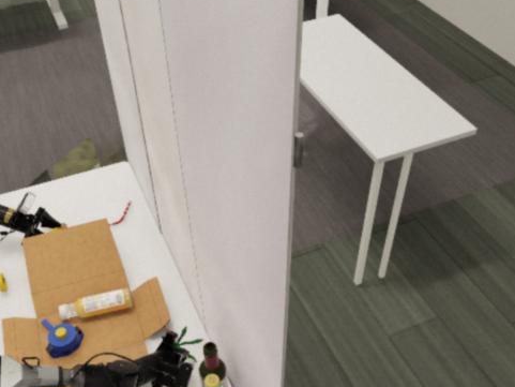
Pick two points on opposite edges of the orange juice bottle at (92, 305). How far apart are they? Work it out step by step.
Actual size ≈ 17.0 cm
Endpoints: (66, 311), (130, 297)
Size in pixels = √((130 - 66)² + (311 - 297)²) = 66 px
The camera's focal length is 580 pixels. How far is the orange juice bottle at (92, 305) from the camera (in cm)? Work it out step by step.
Depth = focal length · actual size / size in pixels = 580 · 17.0 / 66 = 149.4 cm
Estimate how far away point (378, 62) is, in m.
2.409
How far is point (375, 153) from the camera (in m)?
2.000
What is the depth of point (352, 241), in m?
2.756
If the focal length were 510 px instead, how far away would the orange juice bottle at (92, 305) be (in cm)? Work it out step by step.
Depth = focal length · actual size / size in pixels = 510 · 17.0 / 66 = 131.4 cm
